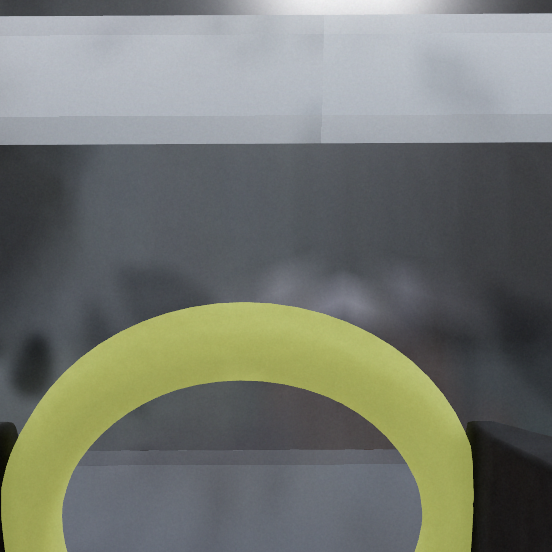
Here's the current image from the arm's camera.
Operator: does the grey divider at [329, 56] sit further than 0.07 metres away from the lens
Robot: Yep
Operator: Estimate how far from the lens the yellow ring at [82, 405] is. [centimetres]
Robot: 9.4 centimetres
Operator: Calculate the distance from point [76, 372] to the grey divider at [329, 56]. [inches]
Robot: 2.1 inches
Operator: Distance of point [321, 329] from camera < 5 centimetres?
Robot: Nope
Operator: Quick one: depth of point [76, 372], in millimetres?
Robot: 95 millimetres
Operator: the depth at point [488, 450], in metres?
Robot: 0.088 metres
